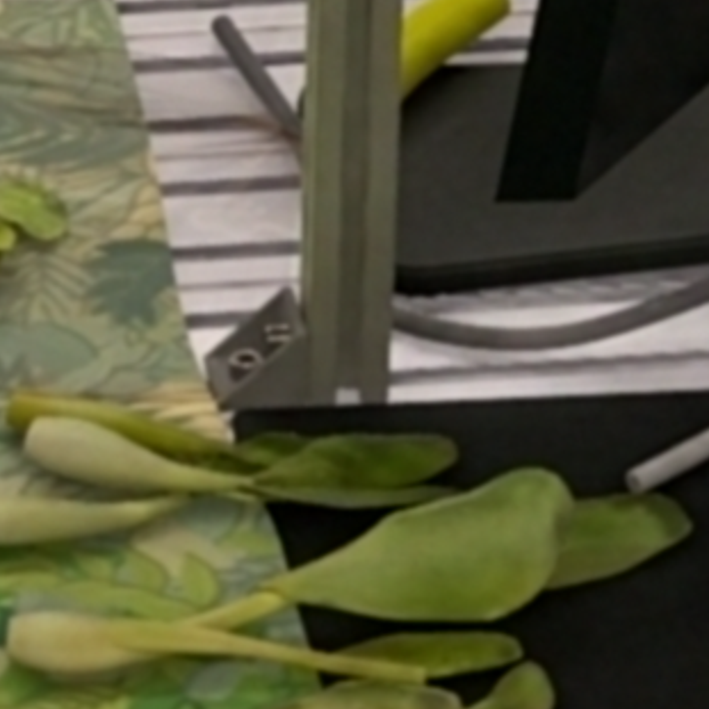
the depth at the pakchoi seen at (78, 441) (meters)? 2.15
the depth at the point at (153, 705) (meters)? 2.07
the depth at the point at (327, 30) (meters)? 2.12
the depth at the point at (324, 413) (meters)? 2.20
the depth at the point at (698, 106) (meters)? 2.33
